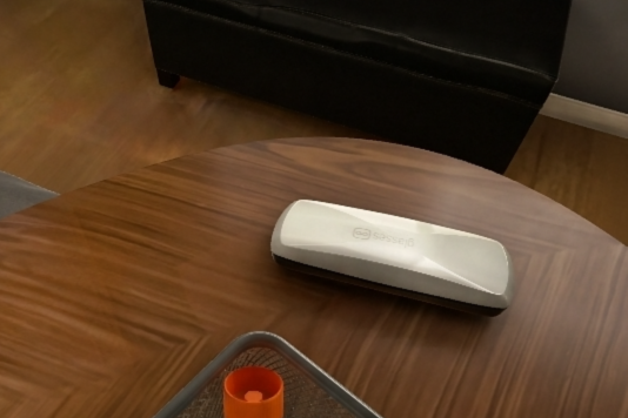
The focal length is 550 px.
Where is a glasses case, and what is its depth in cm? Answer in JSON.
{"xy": [352, 253], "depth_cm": 36.9}
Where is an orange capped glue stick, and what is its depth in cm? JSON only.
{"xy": [260, 412], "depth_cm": 23.2}
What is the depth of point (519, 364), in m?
0.351
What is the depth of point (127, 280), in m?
0.402
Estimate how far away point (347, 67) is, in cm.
160.1
